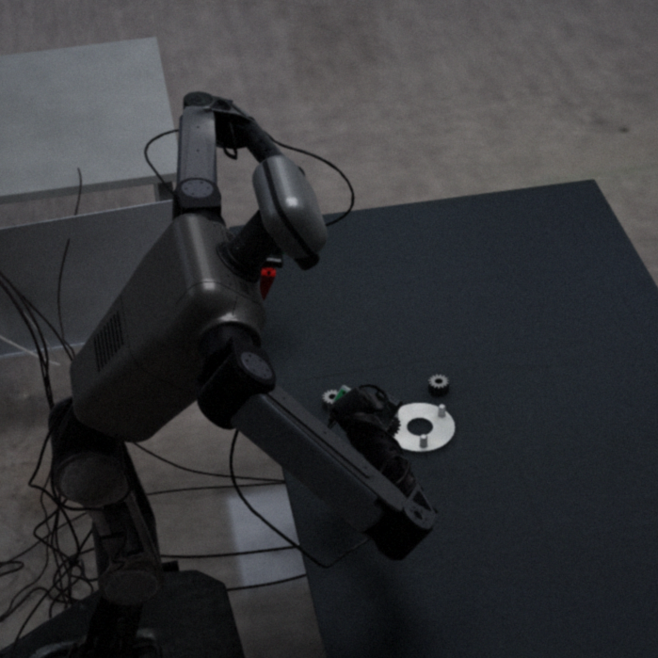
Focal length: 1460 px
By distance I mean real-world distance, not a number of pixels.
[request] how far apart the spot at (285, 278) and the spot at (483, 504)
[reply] Approx. 0.80 m.
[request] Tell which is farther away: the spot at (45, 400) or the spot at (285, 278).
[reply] The spot at (45, 400).
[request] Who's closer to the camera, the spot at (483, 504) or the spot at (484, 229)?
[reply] The spot at (483, 504).
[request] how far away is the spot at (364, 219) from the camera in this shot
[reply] Approx. 3.43 m.
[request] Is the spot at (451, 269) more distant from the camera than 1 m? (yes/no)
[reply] Yes.
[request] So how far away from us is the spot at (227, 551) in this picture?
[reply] Approx. 3.84 m.
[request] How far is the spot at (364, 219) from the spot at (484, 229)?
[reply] Approx. 0.28 m.
